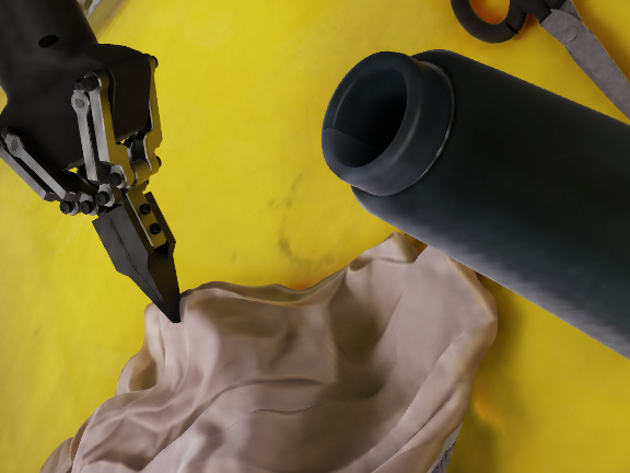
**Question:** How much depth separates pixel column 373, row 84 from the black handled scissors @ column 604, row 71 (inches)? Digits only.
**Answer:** 6

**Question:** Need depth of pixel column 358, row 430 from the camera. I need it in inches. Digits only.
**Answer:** 21

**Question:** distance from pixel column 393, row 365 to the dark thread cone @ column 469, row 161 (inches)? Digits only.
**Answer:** 9

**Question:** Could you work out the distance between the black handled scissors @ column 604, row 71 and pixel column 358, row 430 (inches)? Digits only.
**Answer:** 7

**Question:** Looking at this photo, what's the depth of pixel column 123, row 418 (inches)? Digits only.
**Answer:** 23

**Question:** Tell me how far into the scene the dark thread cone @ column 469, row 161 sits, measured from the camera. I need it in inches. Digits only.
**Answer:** 13

